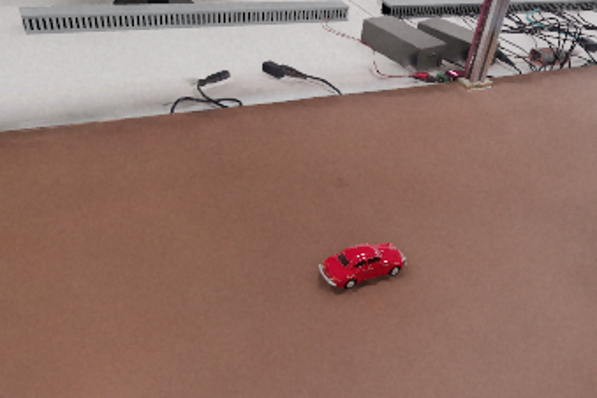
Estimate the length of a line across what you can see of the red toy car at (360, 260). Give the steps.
Actual span ≈ 4.6 cm
Edges: (356, 245), (366, 278)
Span in pixels = √((366 - 356)² + (278 - 245)²) = 34 px
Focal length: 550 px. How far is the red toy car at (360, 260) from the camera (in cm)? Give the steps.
Distance from the camera = focal length · actual span / span in pixels = 550 · 4.6 / 34 = 74.4 cm
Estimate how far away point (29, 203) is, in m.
0.752
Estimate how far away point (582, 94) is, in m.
1.372
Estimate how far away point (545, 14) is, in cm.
188.8
